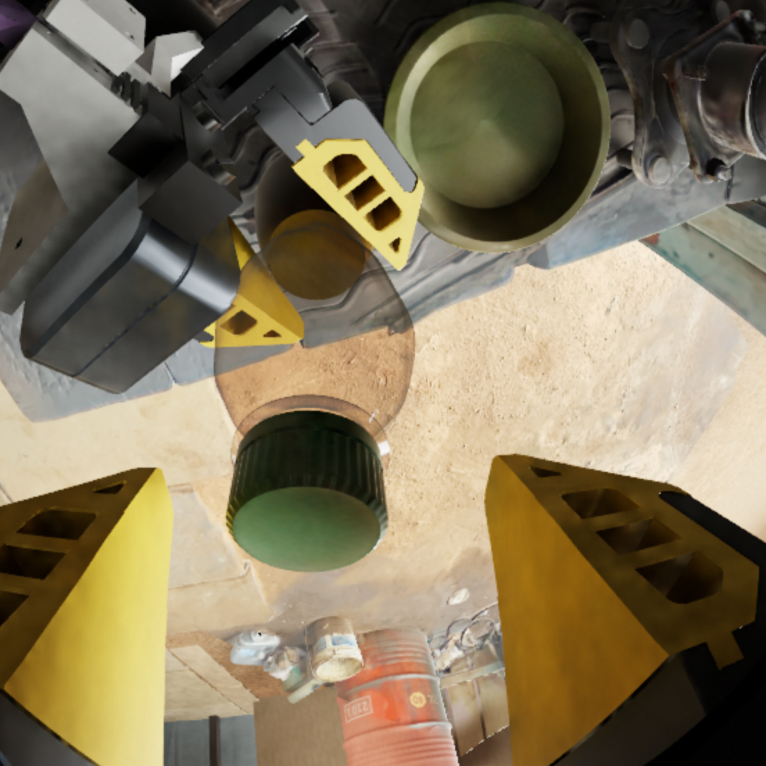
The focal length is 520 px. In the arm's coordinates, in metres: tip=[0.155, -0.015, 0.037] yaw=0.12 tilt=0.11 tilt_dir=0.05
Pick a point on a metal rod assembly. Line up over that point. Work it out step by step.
Metal rod assembly: pixel (687, 64)
Going straight down, the gripper lands at: (287, 267)
Offset right in the picture ≈ 0.200 m
Offset up in the picture ≈ 0.088 m
Picture right, in the arm's axes = (cos(yaw), sin(yaw)) = (cos(0.12), sin(0.12)) = (0.993, 0.120)
Picture up, in the arm's axes = (-sin(yaw), cos(yaw)) = (-0.120, 0.993)
Move = offset right × picture right + offset up × picture up = 0.200 × (0.993, 0.120) + 0.088 × (-0.120, 0.993) = (0.188, 0.111) m
Goal = tip + move = (0.155, -0.015) + (0.188, 0.111) = (0.343, 0.096) m
Distance to move = √(0.188² + 0.111²) = 0.218 m
Lined up already (within 0.02 m)? 0.218 ≥ 0.02, so no
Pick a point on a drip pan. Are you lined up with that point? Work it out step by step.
Drip pan: pixel (484, 147)
Going straight down, the gripper lands at: (287, 267)
Offset right in the picture ≈ 0.117 m
Offset up in the picture ≈ 0.026 m
Picture right, in the arm's axes = (cos(yaw), sin(yaw)) = (cos(0.12), sin(0.12)) = (0.993, 0.120)
Picture up, in the arm's axes = (-sin(yaw), cos(yaw)) = (-0.120, 0.993)
Move = offset right × picture right + offset up × picture up = 0.117 × (0.993, 0.120) + 0.026 × (-0.120, 0.993) = (0.113, 0.040) m
Goal = tip + move = (0.155, -0.015) + (0.113, 0.040) = (0.268, 0.025) m
Distance to move = √(0.113² + 0.040²) = 0.120 m
Lined up (within 0.02 m)? 0.120 ≥ 0.02, so no
